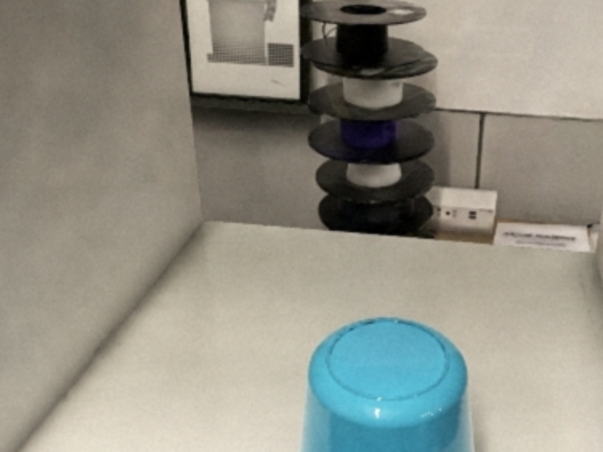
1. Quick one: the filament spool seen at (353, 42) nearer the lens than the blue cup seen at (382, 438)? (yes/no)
No.
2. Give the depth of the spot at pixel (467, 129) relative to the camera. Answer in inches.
50.5 in.
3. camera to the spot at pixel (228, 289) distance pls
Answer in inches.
17.7 in.
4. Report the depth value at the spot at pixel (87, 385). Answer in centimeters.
37.9 cm.
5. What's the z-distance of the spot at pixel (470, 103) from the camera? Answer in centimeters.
125.5 cm.
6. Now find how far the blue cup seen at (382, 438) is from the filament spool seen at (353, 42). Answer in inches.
34.8 in.
